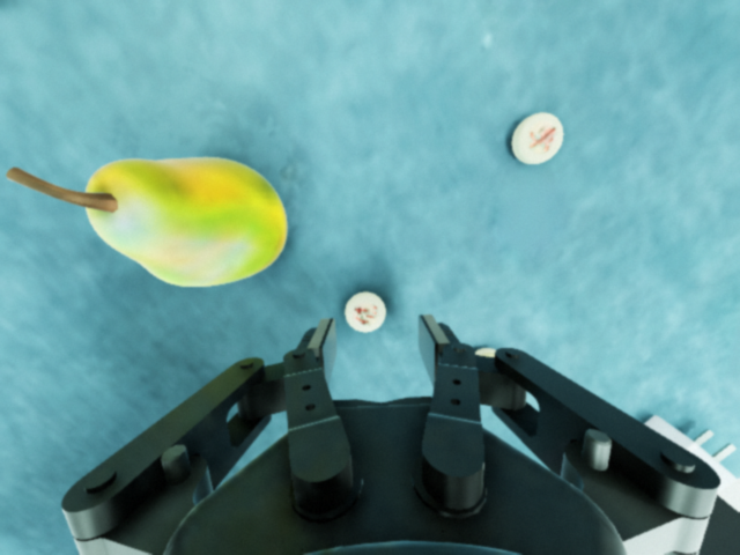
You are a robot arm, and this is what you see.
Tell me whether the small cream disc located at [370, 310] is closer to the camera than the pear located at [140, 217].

no

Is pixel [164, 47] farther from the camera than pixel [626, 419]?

yes

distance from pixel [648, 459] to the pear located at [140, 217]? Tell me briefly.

~149 millimeters

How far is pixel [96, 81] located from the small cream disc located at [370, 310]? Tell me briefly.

It's about 203 millimeters.

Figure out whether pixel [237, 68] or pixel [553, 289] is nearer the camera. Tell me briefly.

Pixel [237, 68] is in front.

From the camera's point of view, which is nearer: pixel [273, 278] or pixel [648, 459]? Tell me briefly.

Pixel [648, 459].

